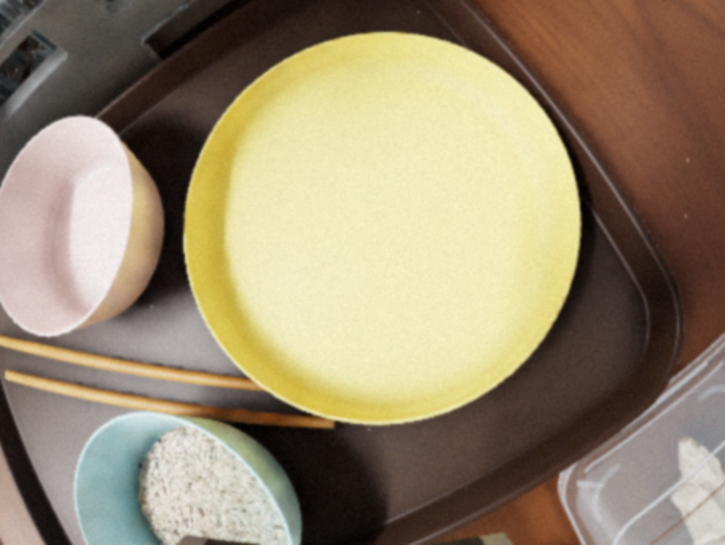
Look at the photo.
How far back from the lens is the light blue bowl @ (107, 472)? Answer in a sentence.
It's about 19.3 centimetres away.
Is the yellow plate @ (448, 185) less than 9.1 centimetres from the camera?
No.
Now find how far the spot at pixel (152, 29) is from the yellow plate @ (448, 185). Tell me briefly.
About 19.4 centimetres, straight-line.
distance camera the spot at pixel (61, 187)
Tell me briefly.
Close to 23.8 centimetres.
